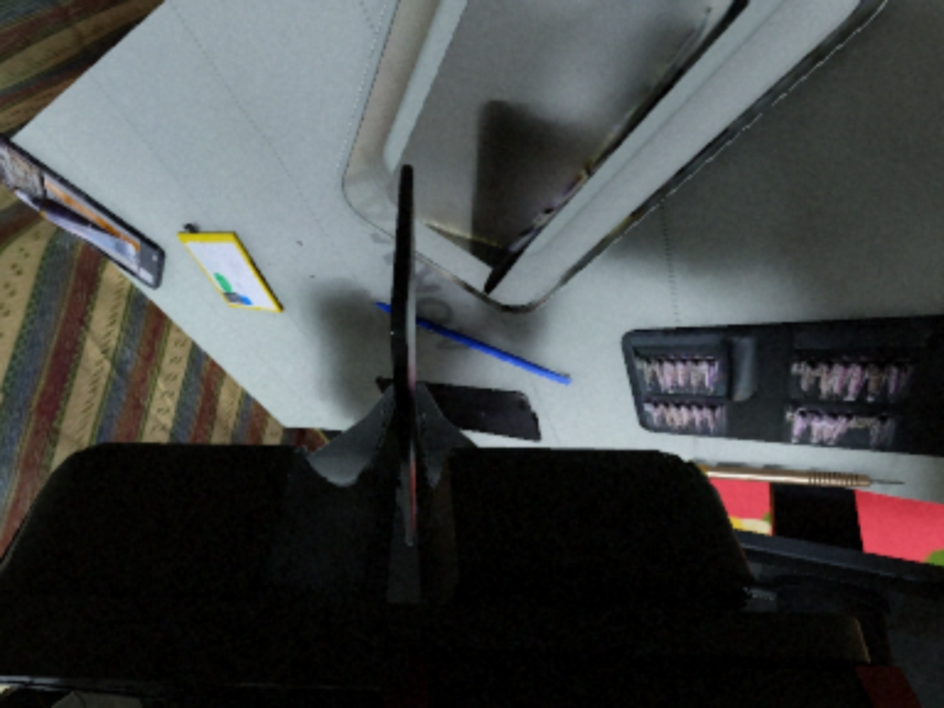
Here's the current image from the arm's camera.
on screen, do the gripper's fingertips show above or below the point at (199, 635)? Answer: above
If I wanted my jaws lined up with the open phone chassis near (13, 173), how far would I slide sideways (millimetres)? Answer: 345 millimetres left
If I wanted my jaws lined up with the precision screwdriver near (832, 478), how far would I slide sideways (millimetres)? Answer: 259 millimetres right
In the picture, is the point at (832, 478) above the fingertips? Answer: no
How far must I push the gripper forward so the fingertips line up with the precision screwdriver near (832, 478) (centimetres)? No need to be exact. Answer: 4 centimetres
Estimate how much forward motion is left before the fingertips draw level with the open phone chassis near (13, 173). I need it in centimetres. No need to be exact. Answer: 27 centimetres
